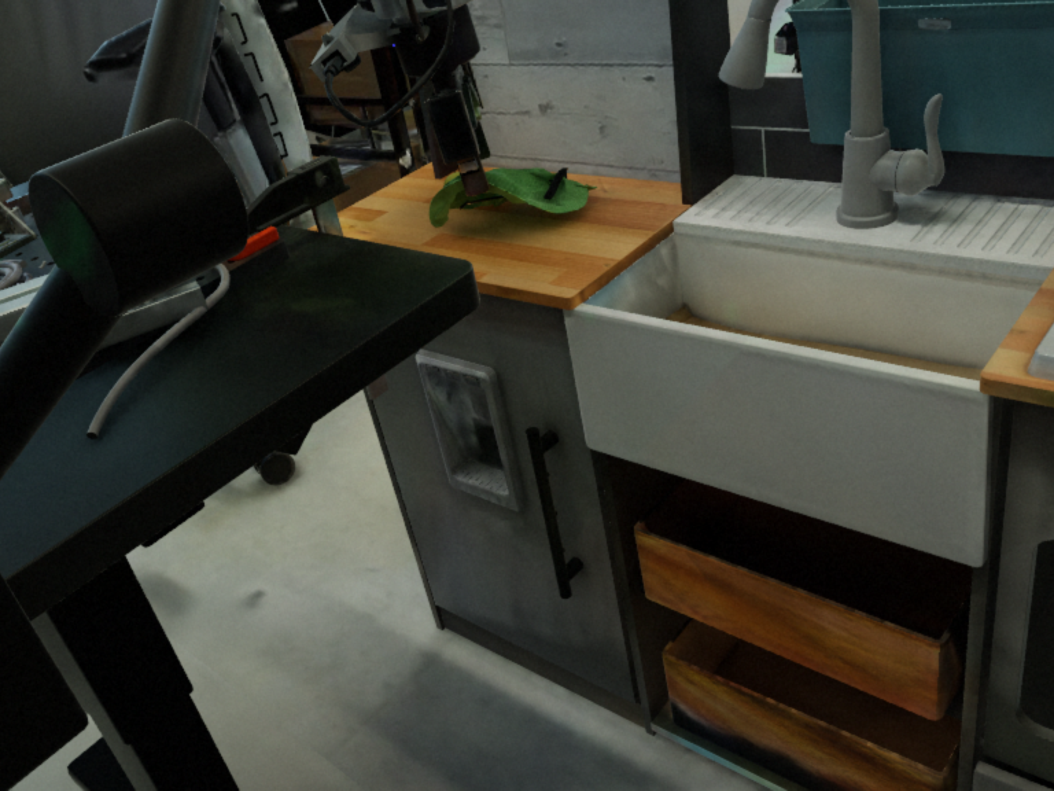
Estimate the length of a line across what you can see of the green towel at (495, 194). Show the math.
Real size ≈ 16.0 cm
Opposite edges: (431, 202), (587, 184)
Size in the image = √((587 − 431)² + (202 − 184)²) = 157 px
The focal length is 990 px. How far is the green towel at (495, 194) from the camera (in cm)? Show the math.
Distance from the camera = focal length × real size / size in the image = 990 × 16.0 / 157 = 100.9 cm
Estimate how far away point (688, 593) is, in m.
0.956
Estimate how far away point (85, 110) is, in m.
2.058
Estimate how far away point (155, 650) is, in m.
0.788
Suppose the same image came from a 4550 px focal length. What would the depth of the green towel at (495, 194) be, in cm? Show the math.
Distance from the camera = focal length × real size / size in the image = 4550 × 16.0 / 157 = 463.7 cm
